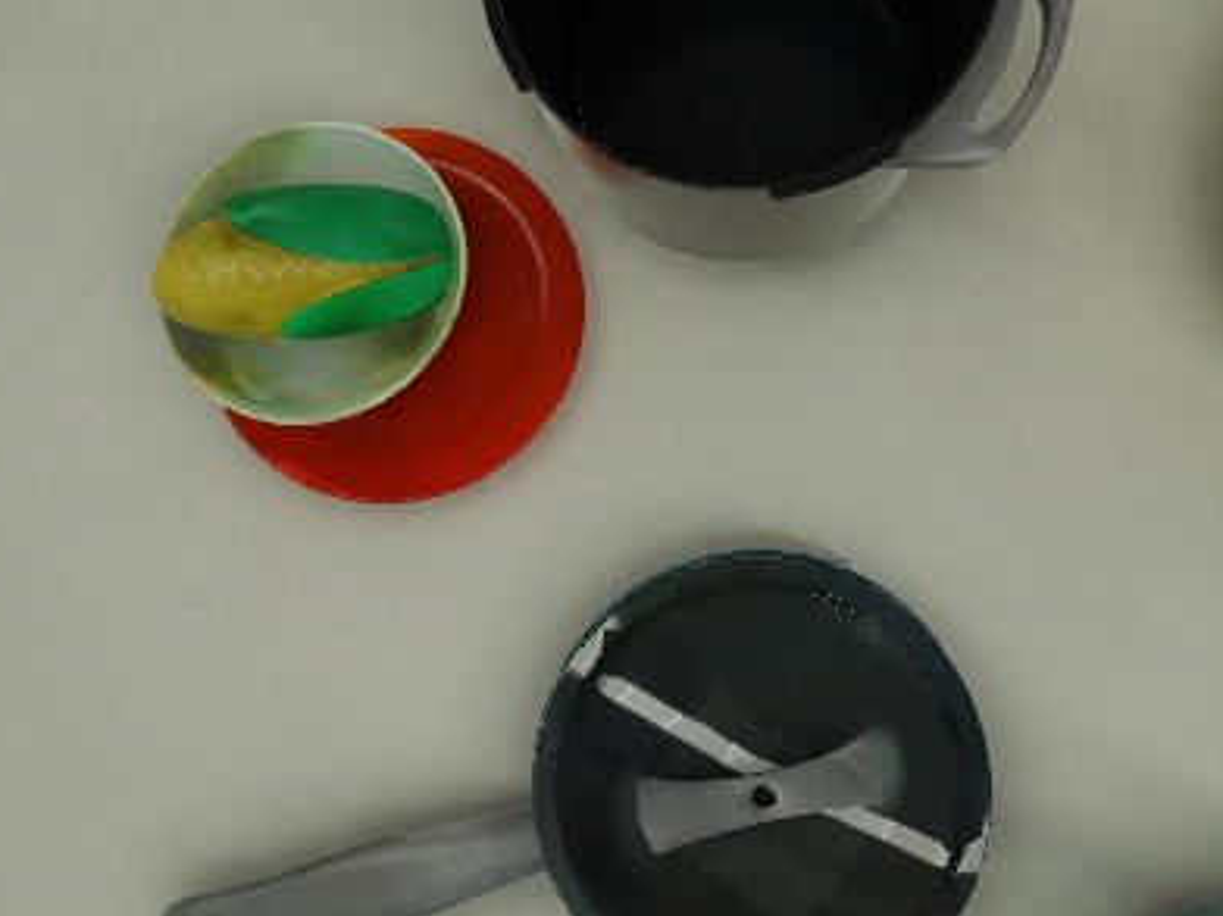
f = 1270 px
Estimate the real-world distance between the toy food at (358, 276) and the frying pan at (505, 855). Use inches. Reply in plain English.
About 5.9 inches, straight-line.
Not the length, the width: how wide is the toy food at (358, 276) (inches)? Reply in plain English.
My estimate is 1.5 inches.
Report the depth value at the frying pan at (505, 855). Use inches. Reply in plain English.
12.5 inches, roughly.
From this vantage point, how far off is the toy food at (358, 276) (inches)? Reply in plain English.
Its depth is about 12.3 inches.
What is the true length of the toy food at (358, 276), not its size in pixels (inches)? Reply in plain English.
close to 2.9 inches
